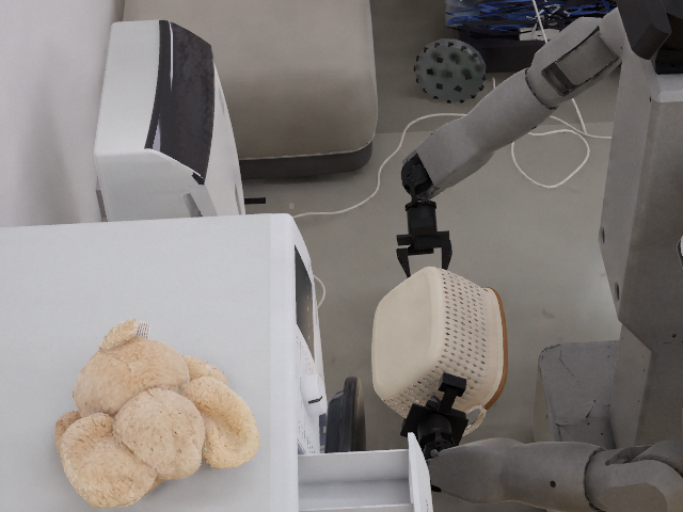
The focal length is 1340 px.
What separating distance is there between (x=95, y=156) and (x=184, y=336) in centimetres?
54.6

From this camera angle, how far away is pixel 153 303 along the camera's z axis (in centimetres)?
178.4

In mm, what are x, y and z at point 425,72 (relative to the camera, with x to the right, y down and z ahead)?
(211, -464, 3373)

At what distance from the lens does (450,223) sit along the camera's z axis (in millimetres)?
3110

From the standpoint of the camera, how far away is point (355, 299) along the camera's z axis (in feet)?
9.672

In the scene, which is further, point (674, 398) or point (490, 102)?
point (490, 102)

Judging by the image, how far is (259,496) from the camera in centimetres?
155.4

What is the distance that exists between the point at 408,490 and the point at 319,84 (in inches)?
60.56

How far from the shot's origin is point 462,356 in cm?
237.5

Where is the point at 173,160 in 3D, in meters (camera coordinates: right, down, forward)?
(-0.274, -0.156, 2.186)

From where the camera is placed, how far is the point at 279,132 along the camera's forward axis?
3.088 meters

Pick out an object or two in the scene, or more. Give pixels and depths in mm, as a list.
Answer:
- cream laundry basket (401, 354): 2433 mm
- white air purifier (145, 106): 2254 mm
- beige plush toy (162, 418): 1488 mm

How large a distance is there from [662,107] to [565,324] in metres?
1.226

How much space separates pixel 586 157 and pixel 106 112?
1410 mm

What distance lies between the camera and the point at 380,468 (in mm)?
1653

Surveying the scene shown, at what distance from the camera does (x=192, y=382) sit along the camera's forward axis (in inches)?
61.63

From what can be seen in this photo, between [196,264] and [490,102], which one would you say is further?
[490,102]

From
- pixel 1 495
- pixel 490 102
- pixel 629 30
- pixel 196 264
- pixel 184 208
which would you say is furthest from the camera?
pixel 490 102
